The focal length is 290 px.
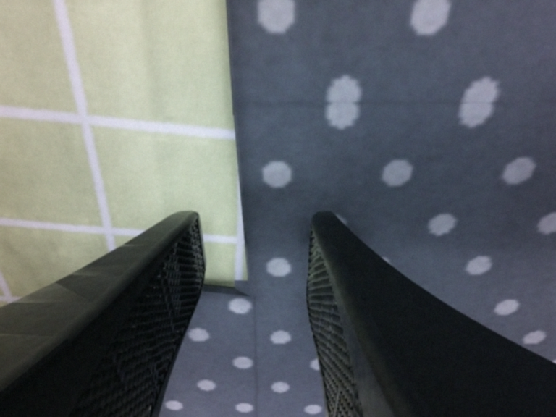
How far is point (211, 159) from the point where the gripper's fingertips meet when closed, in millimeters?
30

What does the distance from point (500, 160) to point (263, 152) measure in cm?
6.9

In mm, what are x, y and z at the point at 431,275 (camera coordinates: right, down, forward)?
(56, 24, 104)

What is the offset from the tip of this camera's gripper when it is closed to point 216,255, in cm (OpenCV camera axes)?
(-1.6, 0.7, 2.1)

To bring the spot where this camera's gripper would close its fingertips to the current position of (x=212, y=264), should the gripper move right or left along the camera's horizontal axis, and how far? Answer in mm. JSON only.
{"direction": "left", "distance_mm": 18}

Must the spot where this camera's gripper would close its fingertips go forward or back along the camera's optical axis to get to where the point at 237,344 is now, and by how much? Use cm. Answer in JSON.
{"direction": "forward", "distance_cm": 3.7}

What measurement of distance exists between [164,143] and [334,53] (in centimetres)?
5.5

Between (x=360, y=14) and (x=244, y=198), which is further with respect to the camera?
(x=244, y=198)

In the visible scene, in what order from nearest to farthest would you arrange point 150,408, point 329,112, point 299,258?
point 150,408
point 329,112
point 299,258

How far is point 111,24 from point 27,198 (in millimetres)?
65

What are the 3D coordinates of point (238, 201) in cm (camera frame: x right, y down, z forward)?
(-1.3, -0.2, 9.7)

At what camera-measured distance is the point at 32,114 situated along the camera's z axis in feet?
0.275

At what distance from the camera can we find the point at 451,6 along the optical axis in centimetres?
6.6

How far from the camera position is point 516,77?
0.073 meters

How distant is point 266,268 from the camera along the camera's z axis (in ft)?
0.339

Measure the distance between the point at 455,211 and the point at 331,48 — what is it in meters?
0.063

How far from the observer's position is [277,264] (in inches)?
4.04

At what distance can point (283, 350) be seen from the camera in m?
0.125

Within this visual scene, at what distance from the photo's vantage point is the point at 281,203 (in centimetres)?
9.1

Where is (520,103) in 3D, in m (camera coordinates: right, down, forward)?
(0.065, -0.028, 0.076)

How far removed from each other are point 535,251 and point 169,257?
119mm

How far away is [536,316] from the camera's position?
4.49 inches

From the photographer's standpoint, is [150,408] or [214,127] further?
[214,127]

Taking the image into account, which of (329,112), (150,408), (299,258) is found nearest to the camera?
(150,408)

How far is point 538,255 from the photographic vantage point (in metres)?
0.100
